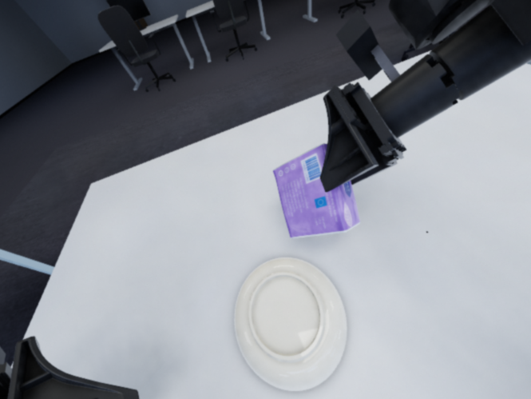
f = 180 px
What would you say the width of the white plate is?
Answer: 16.7 centimetres
